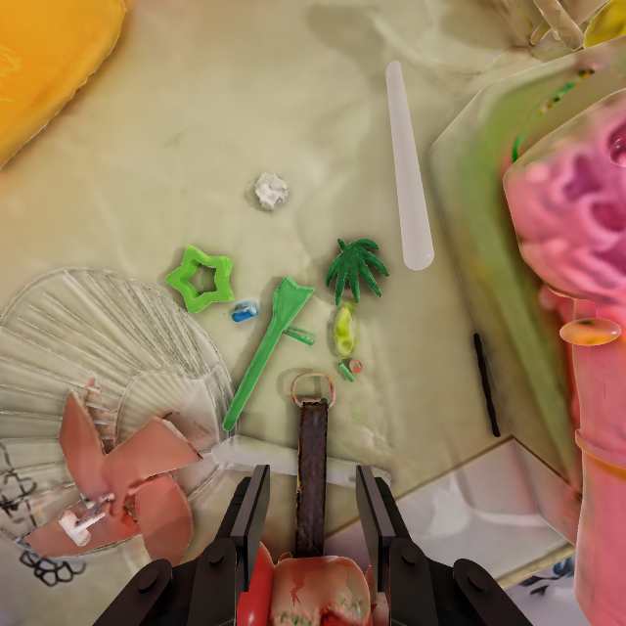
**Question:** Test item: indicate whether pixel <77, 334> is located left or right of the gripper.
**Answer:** left

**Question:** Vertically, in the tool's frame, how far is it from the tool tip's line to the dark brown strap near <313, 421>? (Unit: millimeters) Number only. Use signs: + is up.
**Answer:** 12

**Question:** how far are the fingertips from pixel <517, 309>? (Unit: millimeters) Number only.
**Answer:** 155

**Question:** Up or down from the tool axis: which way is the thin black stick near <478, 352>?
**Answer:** up

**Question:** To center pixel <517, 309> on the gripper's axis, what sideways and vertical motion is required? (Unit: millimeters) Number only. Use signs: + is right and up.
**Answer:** (122, 94)

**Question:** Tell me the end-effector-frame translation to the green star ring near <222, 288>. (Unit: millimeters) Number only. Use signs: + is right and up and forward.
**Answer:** (-64, 109, 40)

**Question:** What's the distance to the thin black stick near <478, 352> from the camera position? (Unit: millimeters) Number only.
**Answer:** 153

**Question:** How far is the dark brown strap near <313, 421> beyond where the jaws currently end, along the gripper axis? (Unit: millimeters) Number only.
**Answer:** 41

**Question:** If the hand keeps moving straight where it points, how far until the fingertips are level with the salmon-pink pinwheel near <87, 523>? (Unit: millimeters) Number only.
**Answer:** 24

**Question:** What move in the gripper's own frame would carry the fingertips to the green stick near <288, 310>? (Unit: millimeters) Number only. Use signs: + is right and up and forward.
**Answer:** (-18, 93, 40)

